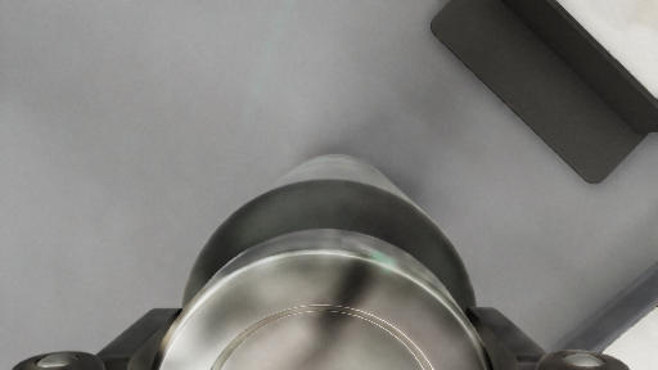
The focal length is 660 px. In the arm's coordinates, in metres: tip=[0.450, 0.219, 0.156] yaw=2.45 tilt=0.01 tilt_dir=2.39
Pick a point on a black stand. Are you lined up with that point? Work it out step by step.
Black stand: at (586, 96)
Going straight down, the gripper lands at: (324, 226)
Gap right in the picture ~ 0.146 m
Gap up in the picture ~ 0.071 m
Picture right, in the arm's axes = (cos(yaw), sin(yaw)) = (cos(2.45), sin(2.45)) = (-0.770, 0.638)
Picture up, in the arm's axes = (-sin(yaw), cos(yaw)) = (-0.638, -0.770)
Move = gap right * picture right + gap up * picture up = 0.146 * (-0.770, 0.638) + 0.071 * (-0.638, -0.770) = (-0.158, 0.038) m
New position = tip + move = (0.450, 0.219) + (-0.158, 0.038) = (0.292, 0.257) m
Distance to move = sqrt((-0.158)**2 + 0.038**2) = 0.163 m
Lined up (within 0.02 m)? 0.163 >= 0.02, so no
